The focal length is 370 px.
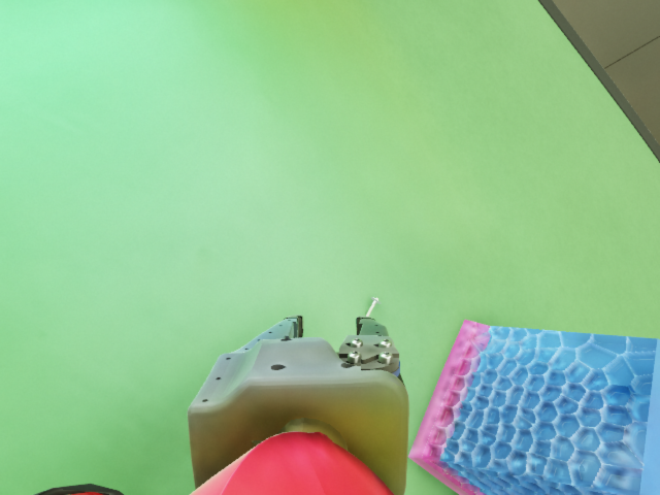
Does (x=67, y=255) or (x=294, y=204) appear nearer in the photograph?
(x=67, y=255)

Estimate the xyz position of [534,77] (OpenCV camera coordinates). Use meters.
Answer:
(0.272, -0.225, 0.496)

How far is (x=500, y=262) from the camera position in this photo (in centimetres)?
38.2

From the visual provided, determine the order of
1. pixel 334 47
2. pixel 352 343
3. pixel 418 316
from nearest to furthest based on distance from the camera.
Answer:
pixel 352 343
pixel 418 316
pixel 334 47

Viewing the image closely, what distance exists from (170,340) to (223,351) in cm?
3.3

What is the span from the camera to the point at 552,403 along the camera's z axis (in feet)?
0.786

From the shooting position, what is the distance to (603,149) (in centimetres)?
54.1

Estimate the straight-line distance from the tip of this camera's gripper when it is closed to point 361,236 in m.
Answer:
0.117

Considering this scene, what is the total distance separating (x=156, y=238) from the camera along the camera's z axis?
9.32 inches

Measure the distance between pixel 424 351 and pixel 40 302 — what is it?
0.266 metres

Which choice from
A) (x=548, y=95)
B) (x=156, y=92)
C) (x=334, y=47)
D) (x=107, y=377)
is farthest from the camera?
(x=548, y=95)

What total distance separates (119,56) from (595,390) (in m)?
0.372

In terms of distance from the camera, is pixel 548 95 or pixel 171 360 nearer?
pixel 171 360

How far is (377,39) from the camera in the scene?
14.68 inches

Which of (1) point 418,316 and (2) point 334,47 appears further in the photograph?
(2) point 334,47

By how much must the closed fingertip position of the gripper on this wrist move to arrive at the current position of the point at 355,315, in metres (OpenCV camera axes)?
(0.018, 0.011, 0.083)

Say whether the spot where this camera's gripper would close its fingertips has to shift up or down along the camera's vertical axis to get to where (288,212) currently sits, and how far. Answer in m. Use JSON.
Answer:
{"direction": "up", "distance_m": 0.067}

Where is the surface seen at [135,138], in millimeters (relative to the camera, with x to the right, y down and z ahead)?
(-127, -71, 245)

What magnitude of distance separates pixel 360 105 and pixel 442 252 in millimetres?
155

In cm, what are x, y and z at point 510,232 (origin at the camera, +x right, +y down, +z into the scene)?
(19.4, -1.6, 40.1)

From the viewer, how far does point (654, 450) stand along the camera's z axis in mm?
188

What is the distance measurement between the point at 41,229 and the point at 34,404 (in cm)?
9.3

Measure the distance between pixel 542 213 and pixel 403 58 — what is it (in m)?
0.238

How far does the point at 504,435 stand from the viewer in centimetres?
25.0

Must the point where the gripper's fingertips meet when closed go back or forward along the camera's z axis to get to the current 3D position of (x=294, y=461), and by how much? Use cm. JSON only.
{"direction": "back", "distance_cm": 12.8}

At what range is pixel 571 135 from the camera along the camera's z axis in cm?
50.7

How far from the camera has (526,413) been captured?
0.818 ft
